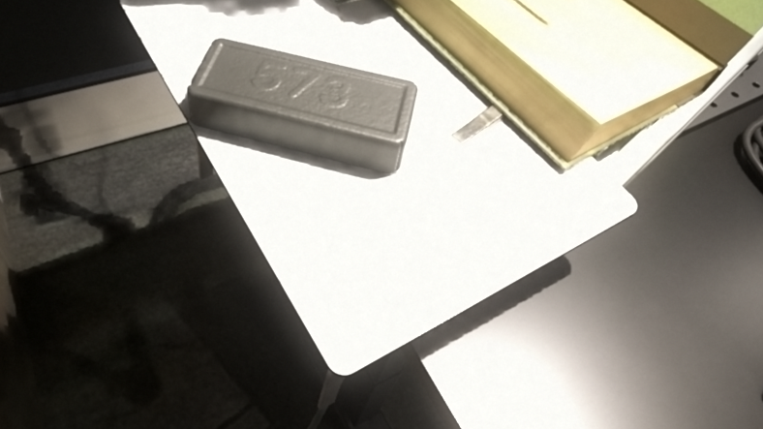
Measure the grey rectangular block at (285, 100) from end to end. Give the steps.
Real size: about 12.5 cm
Edges: (191, 78), (409, 129)
Size in the image = sqrt((409 - 191)^2 + (129 - 78)^2) = 224 px
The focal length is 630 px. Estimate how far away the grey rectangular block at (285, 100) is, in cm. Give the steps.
Depth = focal length * real size / size in the image = 630 * 12.5 / 224 = 35.2 cm
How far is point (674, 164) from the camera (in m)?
0.45
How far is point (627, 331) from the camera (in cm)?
37.0
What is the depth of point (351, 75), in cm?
36.5
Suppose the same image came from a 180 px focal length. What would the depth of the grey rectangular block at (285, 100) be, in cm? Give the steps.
Depth = focal length * real size / size in the image = 180 * 12.5 / 224 = 10.0 cm
